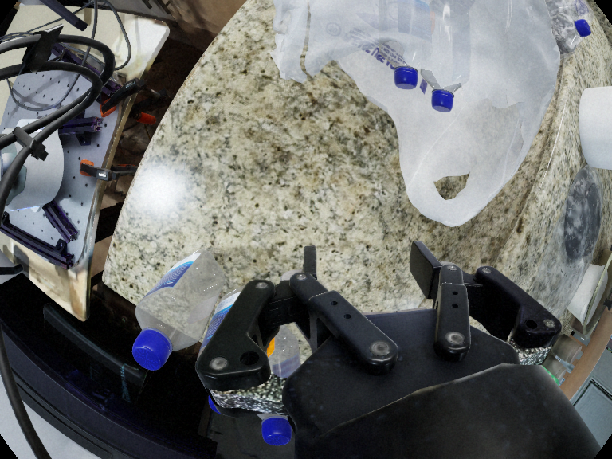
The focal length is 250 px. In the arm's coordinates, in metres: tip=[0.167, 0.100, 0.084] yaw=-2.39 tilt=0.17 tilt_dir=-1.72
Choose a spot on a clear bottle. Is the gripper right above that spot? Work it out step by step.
Clear bottle: pixel (186, 316)
Going straight down, the gripper lands at: (322, 211)
Gap right in the picture ≈ -0.145 m
Gap up in the picture ≈ -0.060 m
Picture right, in the arm's axes = (cos(yaw), sin(yaw)) = (cos(-2.39), sin(-2.39)) = (-0.731, -0.683)
Picture up, in the arm's axes = (-sin(yaw), cos(yaw)) = (0.683, -0.731)
Move = gap right × picture right + gap up × picture up = -0.145 × (-0.731, -0.683) + (-0.060) × (0.683, -0.731) = (0.065, 0.143) m
Goal = tip + move = (0.167, 0.100) + (0.065, 0.143) = (0.232, 0.243) m
Length of the move = √(0.065² + 0.143²) = 0.157 m
Lined up (within 0.02 m)? 0.157 ≥ 0.02, so no
